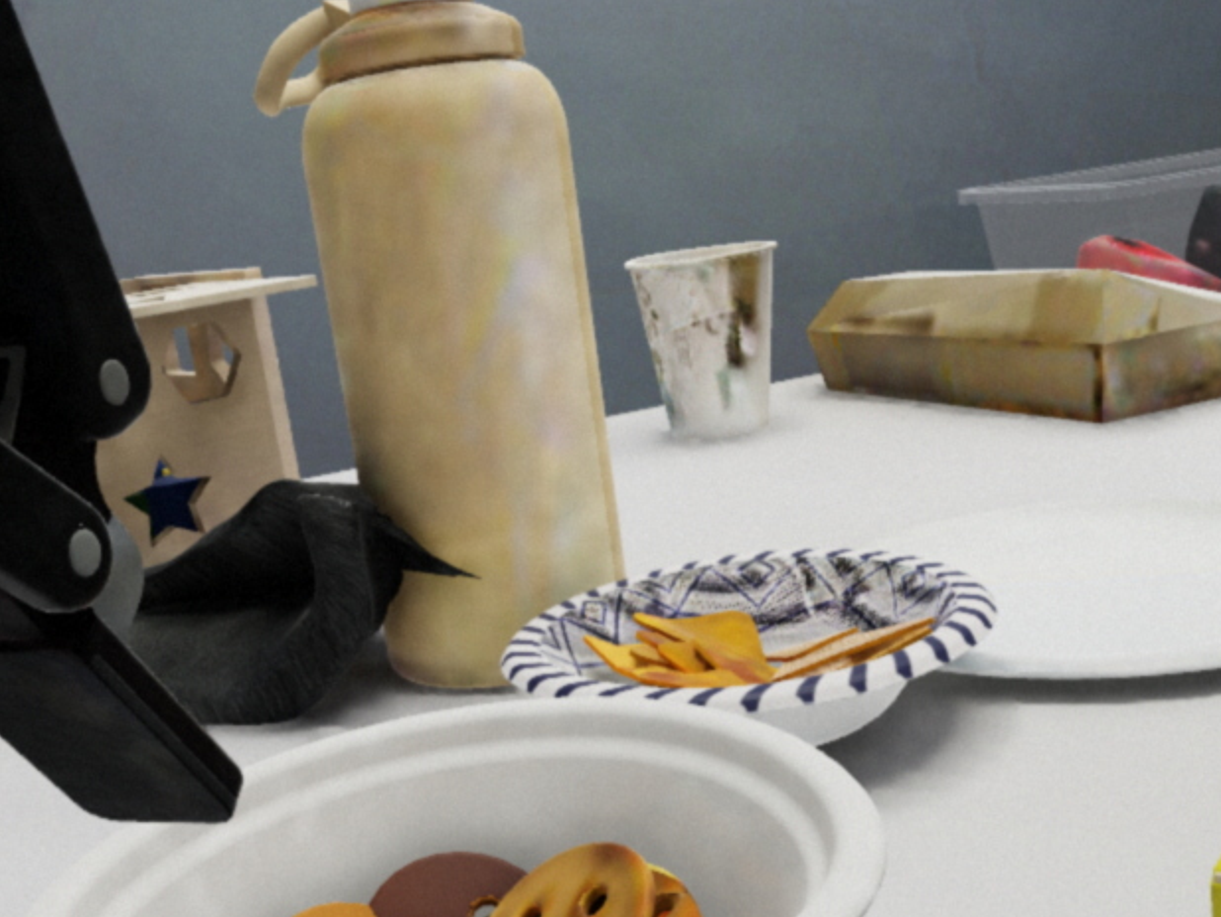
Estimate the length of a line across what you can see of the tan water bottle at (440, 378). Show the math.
Real span ≈ 8.7 cm
Edge pixels: (344, 395), (596, 353)
Span in pixels = √((596 - 344)² + (395 - 353)²) = 255 px
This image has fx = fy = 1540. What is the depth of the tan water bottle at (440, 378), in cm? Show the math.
Depth = focal length × real span / span in pixels = 1540 × 8.7 / 255 = 52.5 cm
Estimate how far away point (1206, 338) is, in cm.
82.0
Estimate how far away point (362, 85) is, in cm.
48.6
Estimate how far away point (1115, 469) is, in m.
0.71
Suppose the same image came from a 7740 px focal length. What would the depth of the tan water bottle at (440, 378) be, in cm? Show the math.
Depth = focal length × real span / span in pixels = 7740 × 8.7 / 255 = 264.1 cm
